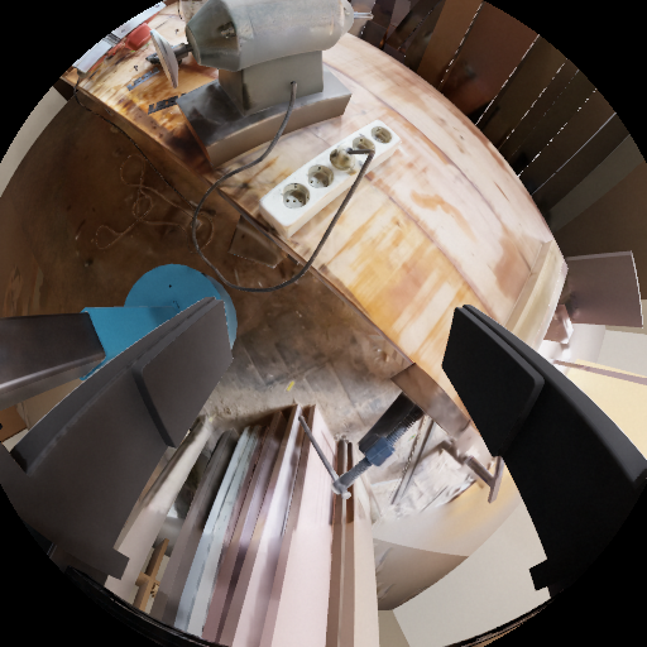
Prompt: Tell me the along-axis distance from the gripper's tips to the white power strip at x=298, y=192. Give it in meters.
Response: I'd say 0.297 meters.

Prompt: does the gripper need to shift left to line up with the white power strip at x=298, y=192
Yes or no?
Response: yes

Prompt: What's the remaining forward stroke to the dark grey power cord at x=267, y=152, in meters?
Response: 0.267 meters more.

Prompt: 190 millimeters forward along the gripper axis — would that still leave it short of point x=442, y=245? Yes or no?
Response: yes

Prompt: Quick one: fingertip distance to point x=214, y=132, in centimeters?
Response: It measures 36.4 centimeters.

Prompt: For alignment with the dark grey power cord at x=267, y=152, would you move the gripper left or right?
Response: Confirmed: left.

